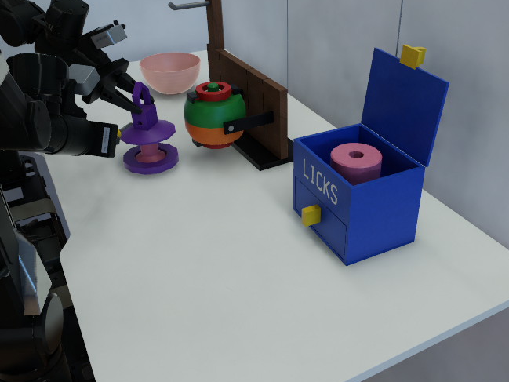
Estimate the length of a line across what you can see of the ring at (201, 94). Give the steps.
Actual size ≈ 6.9 cm
Edge pixels: (195, 91), (232, 91)
Apparent size = 232 - 195 = 37 px
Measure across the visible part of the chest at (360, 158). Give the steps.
Actual size ≈ 31.6 cm
Edge pixels: (338, 258), (384, 51)
Apparent size = sqrt((384 - 338)^2 + (258 - 51)^2) = 212 px
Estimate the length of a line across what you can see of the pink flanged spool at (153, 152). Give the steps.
Actual size ≈ 4.9 cm
Edge pixels: (137, 155), (163, 151)
Apparent size = sqrt((163 - 137)^2 + (155 - 151)^2) = 26 px
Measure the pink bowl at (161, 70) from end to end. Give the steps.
Actual size ≈ 13.1 cm
Edge pixels: (142, 73), (199, 73)
Apparent size = 199 - 142 = 57 px
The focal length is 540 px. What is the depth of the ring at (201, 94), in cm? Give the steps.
Distance = focal length * actual size / apparent size = 540 * 6.9 / 37 = 100.7 cm
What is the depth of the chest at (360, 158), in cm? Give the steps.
Distance = focal length * actual size / apparent size = 540 * 31.6 / 212 = 80.5 cm
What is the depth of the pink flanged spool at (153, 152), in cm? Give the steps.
Distance = focal length * actual size / apparent size = 540 * 4.9 / 26 = 101.8 cm
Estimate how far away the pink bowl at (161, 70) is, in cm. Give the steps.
Distance = focal length * actual size / apparent size = 540 * 13.1 / 57 = 124.1 cm
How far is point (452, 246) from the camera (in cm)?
82.1
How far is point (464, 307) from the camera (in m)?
0.711
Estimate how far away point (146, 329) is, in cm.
67.3
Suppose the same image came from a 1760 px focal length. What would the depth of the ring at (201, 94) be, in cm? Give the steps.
Distance = focal length * actual size / apparent size = 1760 * 6.9 / 37 = 328.2 cm
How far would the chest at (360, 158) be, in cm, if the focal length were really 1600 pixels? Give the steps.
Distance = focal length * actual size / apparent size = 1600 * 31.6 / 212 = 238.5 cm
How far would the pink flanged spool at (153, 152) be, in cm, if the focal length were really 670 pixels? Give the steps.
Distance = focal length * actual size / apparent size = 670 * 4.9 / 26 = 126.3 cm
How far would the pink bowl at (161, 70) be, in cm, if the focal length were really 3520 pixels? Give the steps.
Distance = focal length * actual size / apparent size = 3520 * 13.1 / 57 = 809.0 cm
